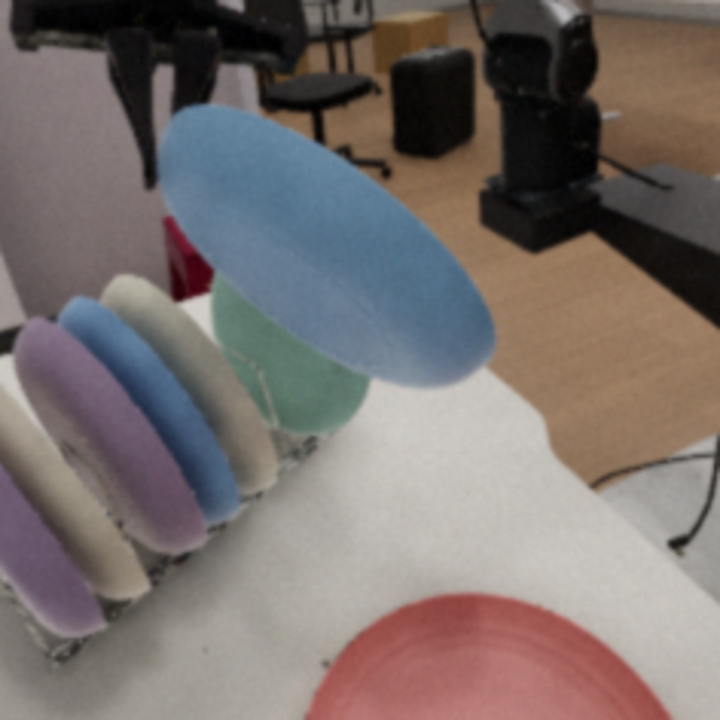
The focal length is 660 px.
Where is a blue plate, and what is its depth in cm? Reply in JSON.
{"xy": [285, 190], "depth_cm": 25.4}
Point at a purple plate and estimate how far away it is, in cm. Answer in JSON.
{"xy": [114, 434], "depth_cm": 38.6}
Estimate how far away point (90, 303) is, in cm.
44.3
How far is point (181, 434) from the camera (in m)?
0.41
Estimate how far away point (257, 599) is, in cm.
46.1
